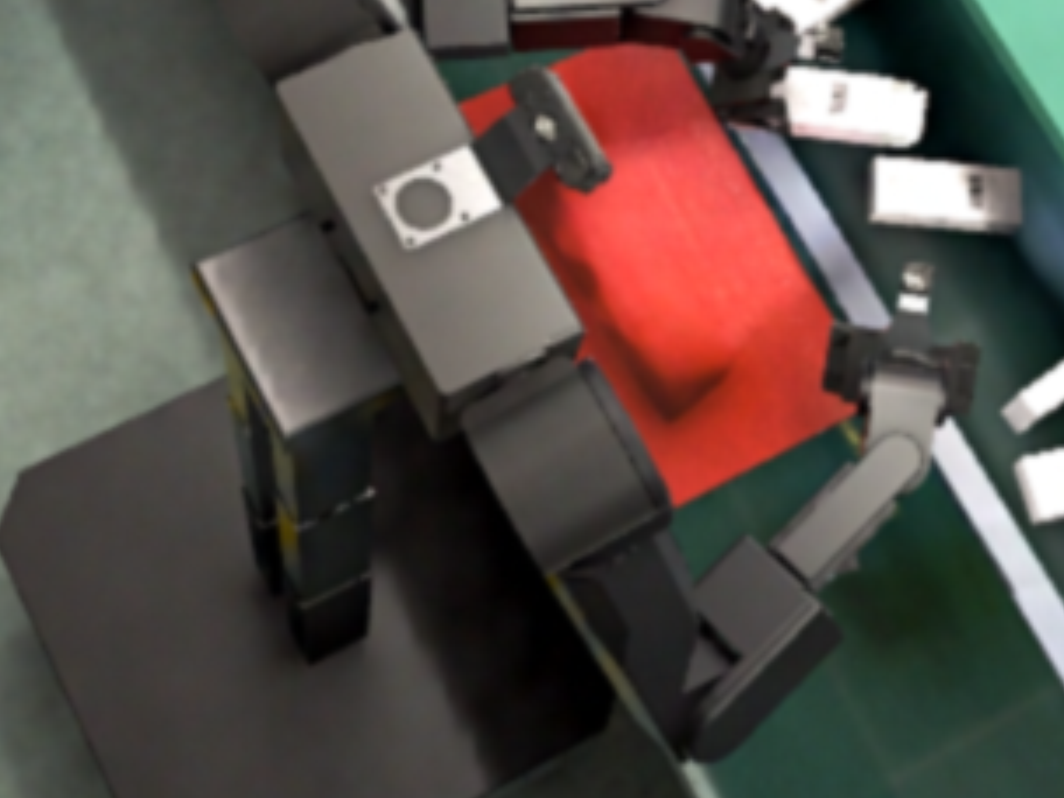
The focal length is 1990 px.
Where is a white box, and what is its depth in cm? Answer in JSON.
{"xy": [922, 187], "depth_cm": 206.9}
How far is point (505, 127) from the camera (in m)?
1.384
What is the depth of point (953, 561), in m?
1.957
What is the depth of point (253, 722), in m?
2.333
